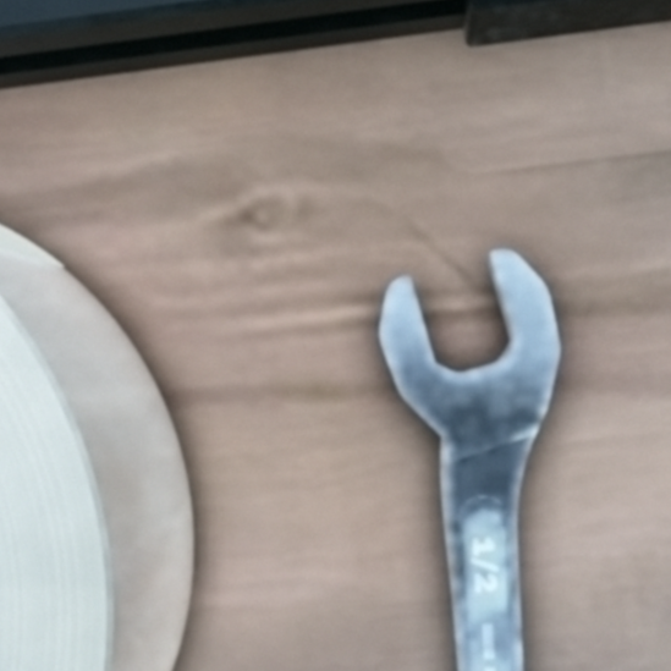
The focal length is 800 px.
What's the camera depth reading for the silver wrench seen at column 477, row 526? Roughly is fine.
Along the camera's viewing axis, the silver wrench seen at column 477, row 526 is 12 centimetres out.
For this image, determine the depth of point column 12, row 579. Roughly is fine.
The z-distance from the camera to point column 12, row 579 is 9 centimetres.
Report the depth value at point column 324, row 230. Roughly is fine.
The estimated depth of point column 324, row 230 from the camera is 13 centimetres.
distance from point column 315, row 331 to the silver wrench seen at column 477, row 526? Roughly is fine.
Straight-line distance, point column 315, row 331 to the silver wrench seen at column 477, row 526: 4 centimetres.
Tell me which of point column 103, row 516 and point column 304, row 438 is more distant from the lens.
In terms of distance to the camera, between point column 103, row 516 and point column 304, row 438 the larger belongs to point column 304, row 438.
